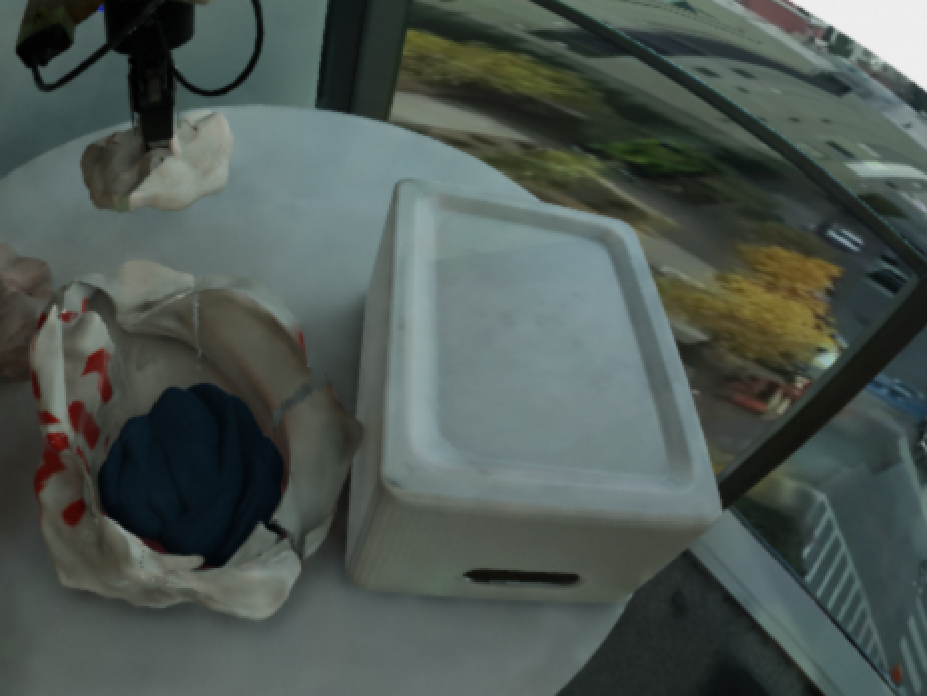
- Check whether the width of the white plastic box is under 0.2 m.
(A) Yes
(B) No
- B
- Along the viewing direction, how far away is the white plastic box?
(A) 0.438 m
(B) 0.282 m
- A
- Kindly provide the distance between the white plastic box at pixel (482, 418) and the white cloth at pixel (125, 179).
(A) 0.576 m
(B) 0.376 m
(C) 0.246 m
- B
